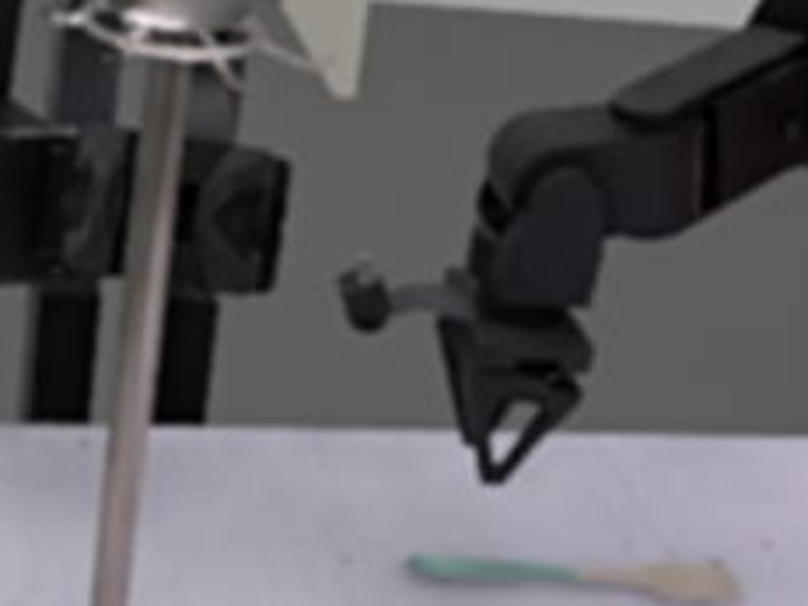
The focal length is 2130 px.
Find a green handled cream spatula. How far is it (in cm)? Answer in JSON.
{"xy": [666, 583], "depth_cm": 128.9}
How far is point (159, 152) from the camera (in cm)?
88.7
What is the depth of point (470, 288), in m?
1.204
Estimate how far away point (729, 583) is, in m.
1.304
